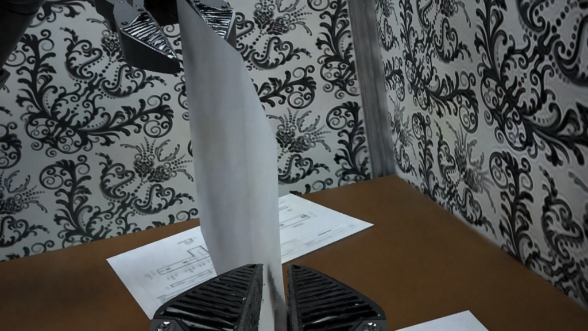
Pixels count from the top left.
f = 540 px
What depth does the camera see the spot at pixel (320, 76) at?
90.7 cm
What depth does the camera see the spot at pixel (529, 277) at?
52.6 cm
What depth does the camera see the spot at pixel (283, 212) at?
79.9 cm
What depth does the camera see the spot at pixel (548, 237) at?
49.4 cm
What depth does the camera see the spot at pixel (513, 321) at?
46.4 cm
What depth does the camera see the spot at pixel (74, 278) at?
70.5 cm
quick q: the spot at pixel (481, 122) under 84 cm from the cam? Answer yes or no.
Yes
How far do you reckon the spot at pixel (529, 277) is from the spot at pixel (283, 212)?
36.7 cm
